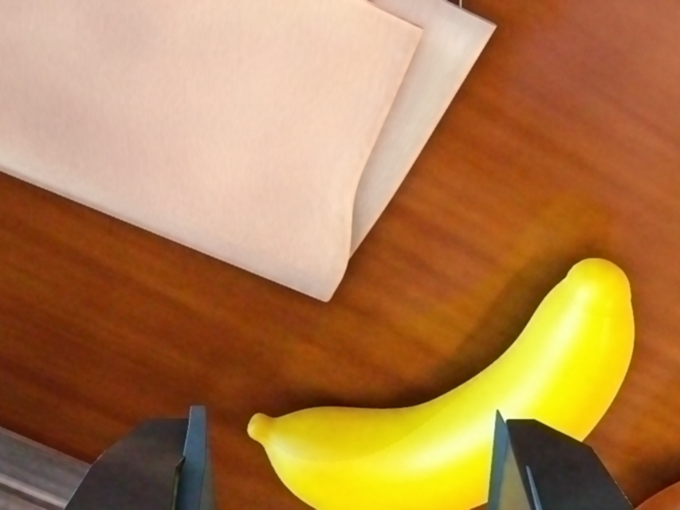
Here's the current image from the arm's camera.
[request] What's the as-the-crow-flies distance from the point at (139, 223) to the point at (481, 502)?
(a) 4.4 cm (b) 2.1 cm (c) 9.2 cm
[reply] (c) 9.2 cm
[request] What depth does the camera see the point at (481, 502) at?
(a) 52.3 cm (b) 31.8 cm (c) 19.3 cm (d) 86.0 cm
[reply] (c) 19.3 cm
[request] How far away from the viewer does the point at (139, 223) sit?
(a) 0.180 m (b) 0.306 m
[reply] (a) 0.180 m
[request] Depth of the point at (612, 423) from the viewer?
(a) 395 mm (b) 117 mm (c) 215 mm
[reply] (c) 215 mm
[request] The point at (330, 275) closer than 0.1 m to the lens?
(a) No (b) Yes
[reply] (a) No
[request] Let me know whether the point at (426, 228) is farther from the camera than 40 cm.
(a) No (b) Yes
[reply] (a) No
